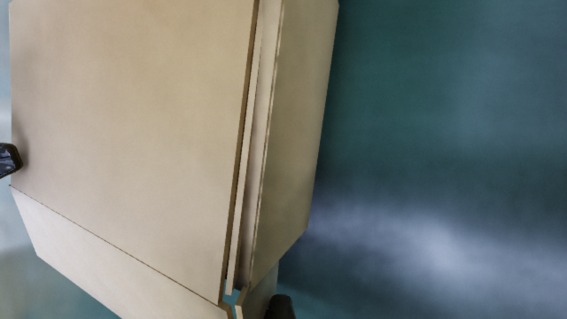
Which is nearer to us in this shot, the spot at (x=14, y=7) or the spot at (x=174, y=151)? Answer: The spot at (x=174, y=151).
Which is closer to the camera if you compare the spot at (x=63, y=49) and the spot at (x=527, y=226)? Answer: Looks like the spot at (x=527, y=226).
If I'm looking through this camera, how far away is the spot at (x=228, y=89)? (in m) Answer: The depth is 0.053 metres.
In this picture, how far from the camera is the spot at (x=548, y=54)? (in m) Answer: Roughly 0.068 metres from the viewpoint.
Could you estimate how far the spot at (x=539, y=49) is from the camera? (in m) Answer: It's 0.069 metres away.
Let me check the distance from the spot at (x=539, y=49) to the spot at (x=174, y=151). (in m) Answer: Straight line: 0.126 metres.
Roughly how far is the spot at (x=14, y=7) from the spot at (x=63, y=49) in the actual scene? (in m) Answer: It's about 0.070 metres.
